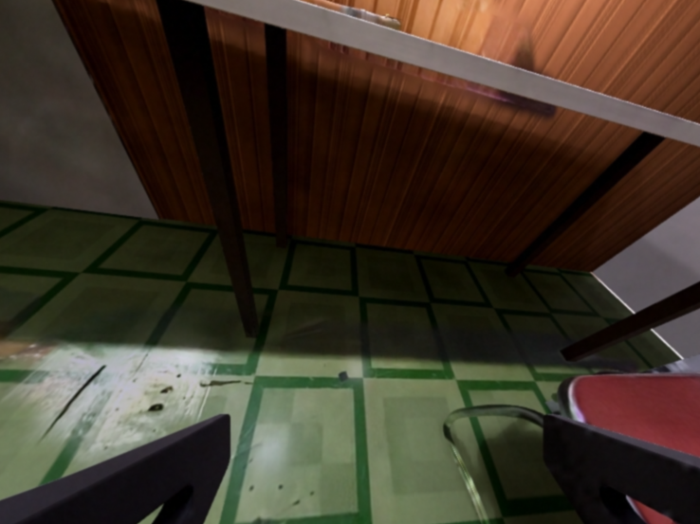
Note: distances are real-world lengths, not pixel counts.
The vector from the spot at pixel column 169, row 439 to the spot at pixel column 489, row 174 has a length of 1.050 m.
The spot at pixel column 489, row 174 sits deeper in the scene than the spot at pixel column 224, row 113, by 0.161 m.
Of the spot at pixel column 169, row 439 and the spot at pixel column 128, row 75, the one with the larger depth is the spot at pixel column 128, row 75.
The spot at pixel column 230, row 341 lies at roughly 0.654 m from the camera.
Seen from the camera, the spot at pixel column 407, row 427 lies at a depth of 0.583 m.
